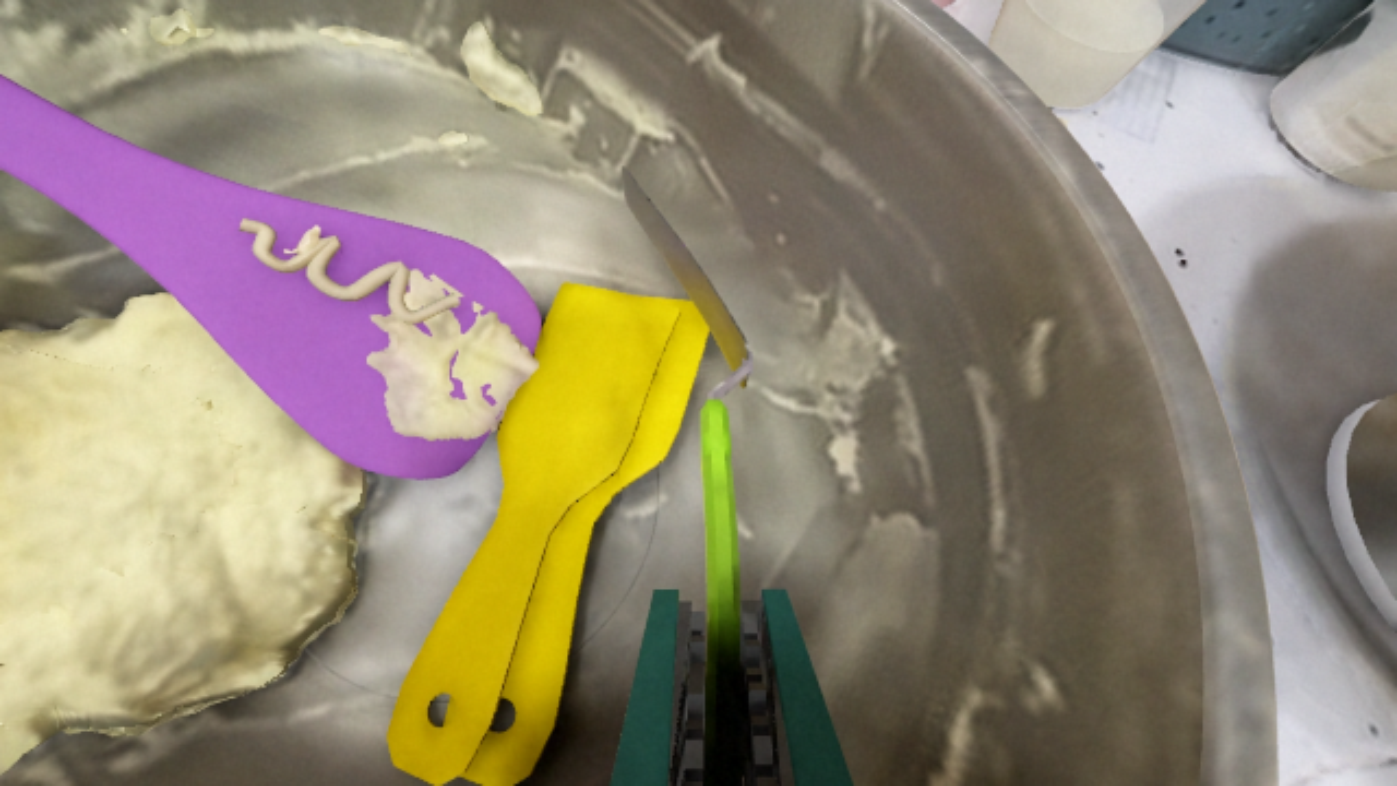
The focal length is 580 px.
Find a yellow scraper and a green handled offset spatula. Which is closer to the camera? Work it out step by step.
Yellow scraper: at (594, 424), depth ≈ 21.4 cm
Green handled offset spatula: at (686, 269), depth ≈ 16.9 cm
Depths: 16.9 < 21.4
Closer to the camera: green handled offset spatula
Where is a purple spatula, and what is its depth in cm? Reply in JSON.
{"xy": [263, 271], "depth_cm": 17.6}
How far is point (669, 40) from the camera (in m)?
0.202
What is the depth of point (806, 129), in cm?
19.4
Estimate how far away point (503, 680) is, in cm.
18.1
